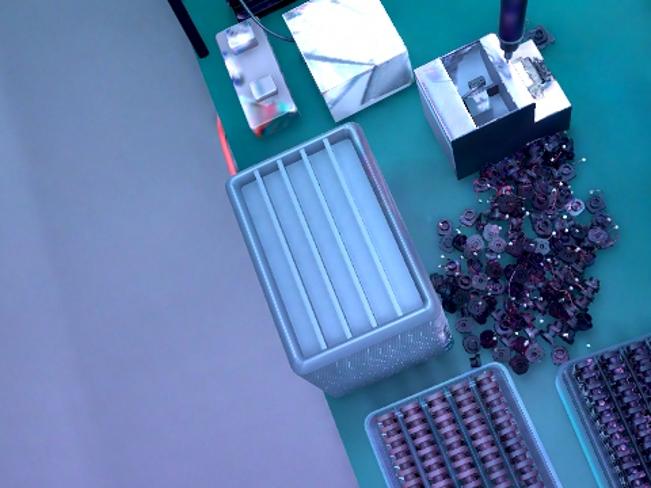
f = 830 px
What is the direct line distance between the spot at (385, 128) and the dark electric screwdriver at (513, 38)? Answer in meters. 0.29
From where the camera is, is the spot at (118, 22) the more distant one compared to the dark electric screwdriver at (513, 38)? Yes
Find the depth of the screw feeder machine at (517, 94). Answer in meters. 1.12
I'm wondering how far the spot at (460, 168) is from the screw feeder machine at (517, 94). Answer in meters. 0.15
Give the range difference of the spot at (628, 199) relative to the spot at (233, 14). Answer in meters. -0.25
